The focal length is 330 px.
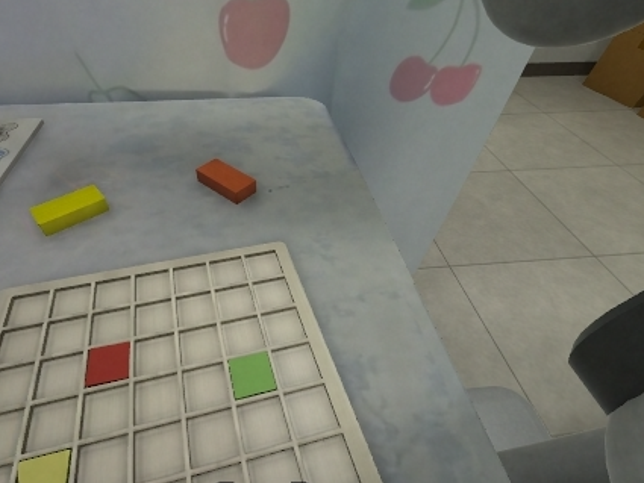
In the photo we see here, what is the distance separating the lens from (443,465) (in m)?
0.19

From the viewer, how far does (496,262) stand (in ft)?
4.63

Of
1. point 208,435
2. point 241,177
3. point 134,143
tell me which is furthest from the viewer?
point 134,143

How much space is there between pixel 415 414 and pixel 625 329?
0.11 metres

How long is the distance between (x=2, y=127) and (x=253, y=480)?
0.49 m

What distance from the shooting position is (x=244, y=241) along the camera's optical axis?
288 millimetres

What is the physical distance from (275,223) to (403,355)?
15.8 centimetres

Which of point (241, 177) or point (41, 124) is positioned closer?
point (241, 177)

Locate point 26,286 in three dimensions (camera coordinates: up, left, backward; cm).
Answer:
(-3.5, 22.5, -21.5)

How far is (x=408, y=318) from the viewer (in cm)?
25.5

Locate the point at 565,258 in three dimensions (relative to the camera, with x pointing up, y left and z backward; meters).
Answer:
(-0.081, -0.923, -1.482)

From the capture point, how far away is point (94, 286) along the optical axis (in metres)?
0.22

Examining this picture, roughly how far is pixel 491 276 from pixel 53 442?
4.657 feet

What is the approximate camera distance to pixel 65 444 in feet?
0.50

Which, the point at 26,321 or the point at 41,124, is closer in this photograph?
the point at 26,321

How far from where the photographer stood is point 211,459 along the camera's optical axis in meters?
0.16

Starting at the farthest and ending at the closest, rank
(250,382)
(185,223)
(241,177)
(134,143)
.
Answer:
(134,143) → (241,177) → (185,223) → (250,382)

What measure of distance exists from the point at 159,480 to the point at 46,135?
1.399 feet

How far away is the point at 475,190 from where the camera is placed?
69.18 inches

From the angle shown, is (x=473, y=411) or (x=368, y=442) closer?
(x=368, y=442)

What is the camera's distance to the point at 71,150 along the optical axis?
0.35 metres

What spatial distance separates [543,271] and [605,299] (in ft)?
0.65

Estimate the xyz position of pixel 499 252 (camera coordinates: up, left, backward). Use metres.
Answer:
(-0.056, -0.674, -1.459)
